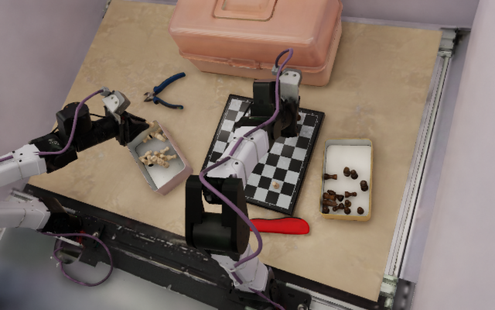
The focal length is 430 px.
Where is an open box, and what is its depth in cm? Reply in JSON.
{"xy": [156, 180], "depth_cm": 123.1}
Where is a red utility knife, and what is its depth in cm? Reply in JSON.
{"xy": [290, 228], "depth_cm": 105.7}
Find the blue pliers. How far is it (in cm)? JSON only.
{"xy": [148, 98], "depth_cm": 132.6}
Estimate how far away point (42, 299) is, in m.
1.216
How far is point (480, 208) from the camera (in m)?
0.253
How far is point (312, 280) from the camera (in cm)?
102.6
